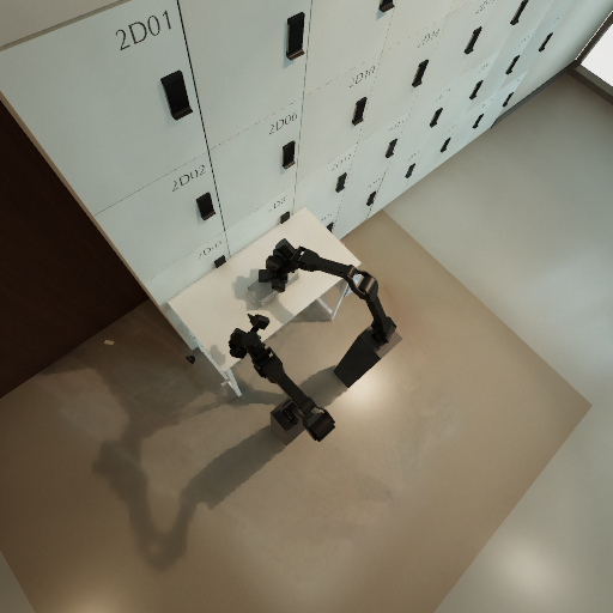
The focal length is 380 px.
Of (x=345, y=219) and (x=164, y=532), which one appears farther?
(x=345, y=219)

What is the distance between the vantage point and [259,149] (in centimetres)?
130.5

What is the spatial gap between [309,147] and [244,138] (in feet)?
1.254

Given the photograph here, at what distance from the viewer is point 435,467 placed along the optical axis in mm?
2205

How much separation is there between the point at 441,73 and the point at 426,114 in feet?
0.855

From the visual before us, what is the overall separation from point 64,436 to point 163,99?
1967 millimetres

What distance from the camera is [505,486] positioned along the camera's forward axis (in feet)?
7.216

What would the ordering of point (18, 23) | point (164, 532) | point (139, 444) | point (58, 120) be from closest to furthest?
point (18, 23)
point (58, 120)
point (164, 532)
point (139, 444)

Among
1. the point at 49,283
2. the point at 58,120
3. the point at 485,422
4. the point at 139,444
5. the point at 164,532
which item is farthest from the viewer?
the point at 485,422

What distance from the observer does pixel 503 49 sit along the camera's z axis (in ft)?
7.056

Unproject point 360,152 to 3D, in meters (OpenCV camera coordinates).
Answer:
(0.269, -0.759, 1.875)

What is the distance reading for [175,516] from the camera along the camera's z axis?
200.4 centimetres

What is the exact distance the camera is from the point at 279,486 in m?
2.099

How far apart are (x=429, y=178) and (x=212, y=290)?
2.129 metres

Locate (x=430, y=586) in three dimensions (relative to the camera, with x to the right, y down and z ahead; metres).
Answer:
(0.647, 1.460, 1.986)

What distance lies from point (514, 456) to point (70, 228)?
2631mm

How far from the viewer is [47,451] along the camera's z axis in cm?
206.4

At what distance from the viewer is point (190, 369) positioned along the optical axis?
2.294 metres

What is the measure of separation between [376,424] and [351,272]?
126.5 cm

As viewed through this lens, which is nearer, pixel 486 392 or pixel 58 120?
pixel 58 120

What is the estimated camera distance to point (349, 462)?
7.136 ft

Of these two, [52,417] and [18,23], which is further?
[52,417]

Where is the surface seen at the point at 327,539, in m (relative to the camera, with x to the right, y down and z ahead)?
(0.112, 1.240, 2.025)
